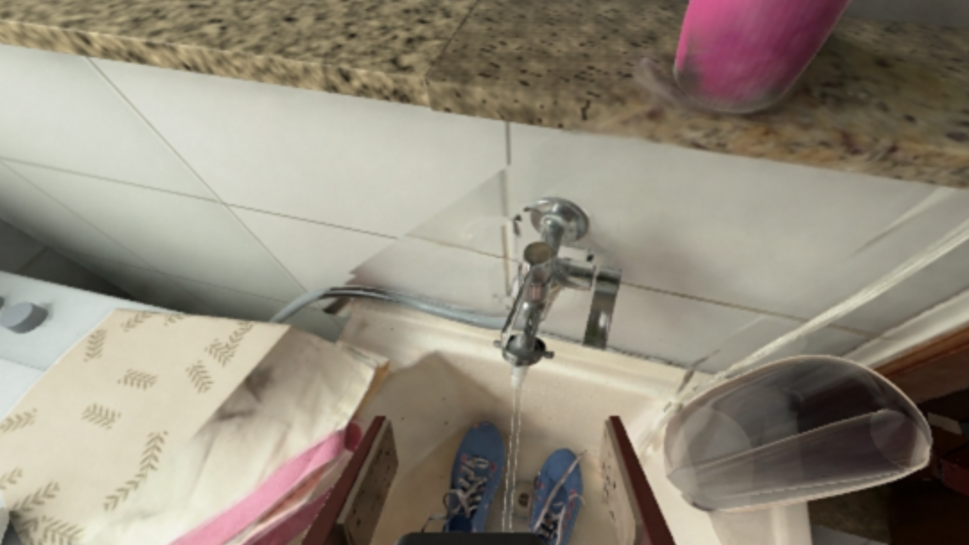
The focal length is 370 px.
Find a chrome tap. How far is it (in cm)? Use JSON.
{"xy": [555, 232], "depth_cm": 29.5}
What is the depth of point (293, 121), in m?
0.293
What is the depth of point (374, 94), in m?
0.237
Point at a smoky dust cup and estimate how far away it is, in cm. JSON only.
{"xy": [806, 443], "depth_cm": 22.3}
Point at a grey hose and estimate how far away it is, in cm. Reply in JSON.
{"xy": [311, 298], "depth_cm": 52.2}
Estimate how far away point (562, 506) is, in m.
0.581
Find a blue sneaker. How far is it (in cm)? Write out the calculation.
Location: (483, 479)
Opposite edges: (450, 474), (495, 494)
Size in pixels = √((495 − 450)² + (494 − 474)²) = 49 px
Actual size ≈ 7.8 cm
Distance = focal length × actual size ÷ size in pixels = 370 × 7.8 ÷ 49 = 58.9 cm
